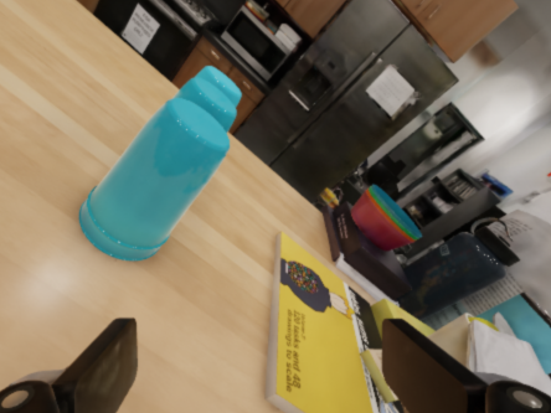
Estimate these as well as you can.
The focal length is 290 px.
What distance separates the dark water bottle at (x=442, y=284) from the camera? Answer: 54.2 cm.
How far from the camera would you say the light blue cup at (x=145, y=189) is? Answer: 18.4 cm.
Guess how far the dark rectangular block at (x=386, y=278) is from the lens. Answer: 52.6 cm.
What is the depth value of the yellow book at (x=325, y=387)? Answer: 27.5 cm.
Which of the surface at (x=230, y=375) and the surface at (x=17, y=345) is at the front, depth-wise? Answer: The surface at (x=17, y=345).
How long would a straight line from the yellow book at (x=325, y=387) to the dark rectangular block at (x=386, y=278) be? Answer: 29.1 cm.
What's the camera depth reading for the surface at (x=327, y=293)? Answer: 40.0 cm.
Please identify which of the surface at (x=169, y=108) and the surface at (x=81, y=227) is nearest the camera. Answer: The surface at (x=169, y=108).
